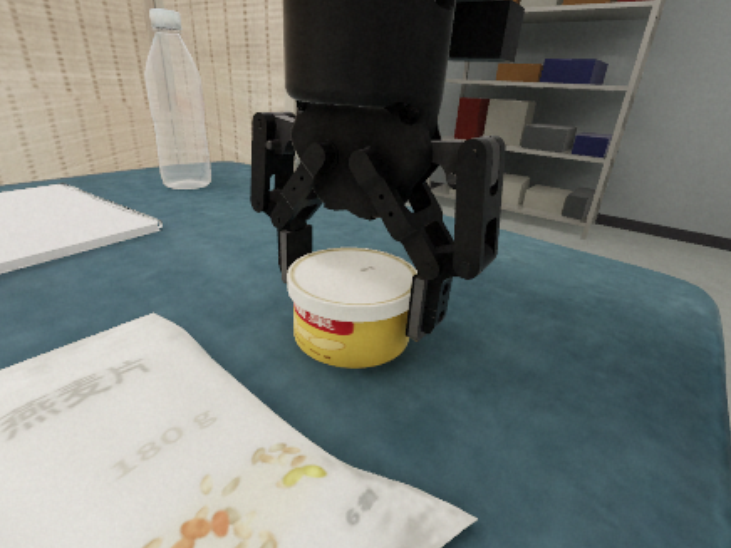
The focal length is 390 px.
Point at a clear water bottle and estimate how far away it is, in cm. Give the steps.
Position in the image: (183, 165)
Edges: (151, 112), (204, 103)
Size in pixels = √((204 - 151)² + (112 - 103)²) = 54 px
Actual size ≈ 6.3 cm
Distance = focal length · actual size / size in pixels = 390 · 6.3 / 54 = 45.5 cm
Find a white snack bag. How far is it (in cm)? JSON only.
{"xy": [111, 486], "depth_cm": 12.3}
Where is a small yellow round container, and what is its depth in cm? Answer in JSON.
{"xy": [352, 351], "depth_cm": 20.3}
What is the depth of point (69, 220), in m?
0.368
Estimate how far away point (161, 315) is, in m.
0.245
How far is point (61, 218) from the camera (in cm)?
37.1
